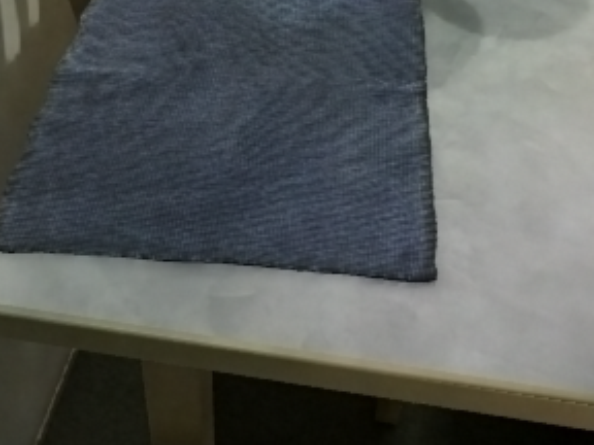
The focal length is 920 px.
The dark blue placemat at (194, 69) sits 816 mm from the camera.
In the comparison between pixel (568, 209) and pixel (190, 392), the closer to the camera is pixel (568, 209).
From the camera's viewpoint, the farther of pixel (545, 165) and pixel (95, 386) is pixel (95, 386).
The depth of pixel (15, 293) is 641 mm.
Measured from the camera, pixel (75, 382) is 1464 mm away.
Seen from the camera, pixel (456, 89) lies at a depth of 817 mm.
